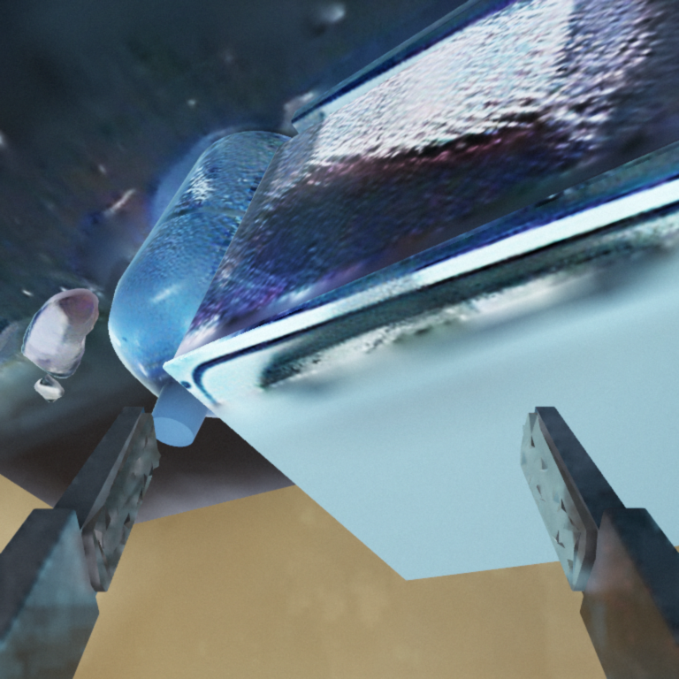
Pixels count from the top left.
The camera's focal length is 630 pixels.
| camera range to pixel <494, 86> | 54.4 cm. |
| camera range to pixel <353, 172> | 60.5 cm. |
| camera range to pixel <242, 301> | 55.5 cm. |
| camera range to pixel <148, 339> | 73.5 cm. |
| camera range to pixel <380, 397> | 53.2 cm. |
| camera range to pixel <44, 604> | 9.6 cm. |
